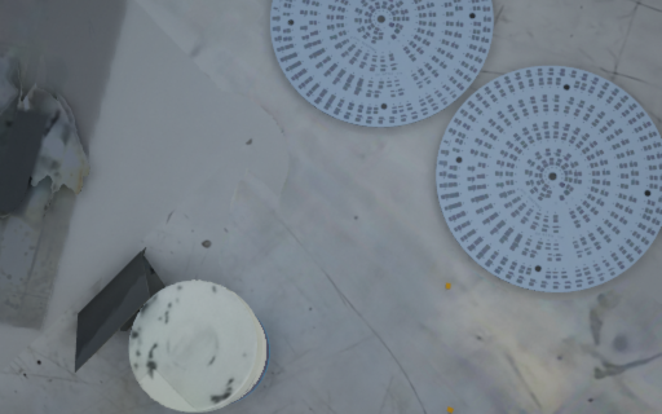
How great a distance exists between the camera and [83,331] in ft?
1.642

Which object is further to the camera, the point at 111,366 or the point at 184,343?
the point at 111,366

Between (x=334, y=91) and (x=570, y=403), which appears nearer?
(x=570, y=403)

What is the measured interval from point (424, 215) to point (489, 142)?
54 millimetres

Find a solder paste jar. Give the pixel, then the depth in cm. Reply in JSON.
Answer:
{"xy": [180, 355], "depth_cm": 46.0}

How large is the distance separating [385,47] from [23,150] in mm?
215

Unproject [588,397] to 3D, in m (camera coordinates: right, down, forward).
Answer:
(0.137, 0.101, 0.521)

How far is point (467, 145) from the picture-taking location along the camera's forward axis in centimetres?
54.8

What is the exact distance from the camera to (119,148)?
56.0cm

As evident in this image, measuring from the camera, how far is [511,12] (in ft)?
1.850

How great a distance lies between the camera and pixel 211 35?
1.870 ft

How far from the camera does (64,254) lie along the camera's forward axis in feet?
1.803

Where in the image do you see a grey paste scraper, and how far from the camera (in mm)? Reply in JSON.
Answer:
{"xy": [128, 287], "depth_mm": 502}

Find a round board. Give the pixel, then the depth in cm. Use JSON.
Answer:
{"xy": [573, 220], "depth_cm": 53.7}

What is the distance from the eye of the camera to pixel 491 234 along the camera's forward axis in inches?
21.16

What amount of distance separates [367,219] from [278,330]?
7.8 centimetres

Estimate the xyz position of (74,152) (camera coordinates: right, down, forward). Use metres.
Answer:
(-0.146, -0.031, 0.558)

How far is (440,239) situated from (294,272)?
0.082 meters

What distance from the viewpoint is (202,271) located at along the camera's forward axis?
0.544m

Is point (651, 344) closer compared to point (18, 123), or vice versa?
point (651, 344)
